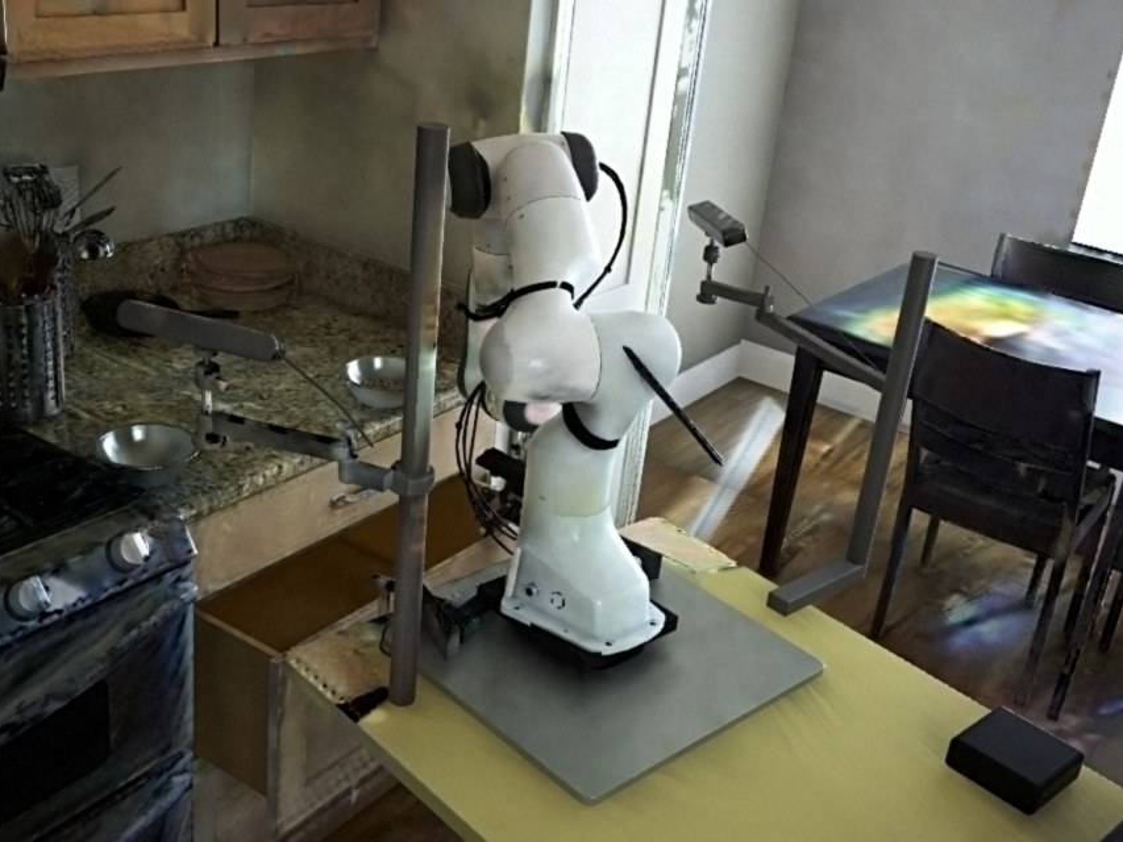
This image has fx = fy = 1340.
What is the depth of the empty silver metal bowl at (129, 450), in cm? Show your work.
Actual span ≈ 12.7 cm
Edges: (93, 455), (194, 455)
Apparent span = 194 − 93 = 101 px
Distance from the camera = focal length × actual span ÷ apparent span = 1340 × 12.7 ÷ 101 = 168.5 cm
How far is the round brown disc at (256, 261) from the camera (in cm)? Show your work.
Actual span ≈ 18.5 cm
Edges: (192, 261), (298, 261)
Apparent span = 298 − 192 = 106 px
Distance from the camera = focal length × actual span ÷ apparent span = 1340 × 18.5 ÷ 106 = 233.9 cm
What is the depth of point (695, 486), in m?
4.041
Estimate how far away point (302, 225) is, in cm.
253.9
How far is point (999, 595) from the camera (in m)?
3.661
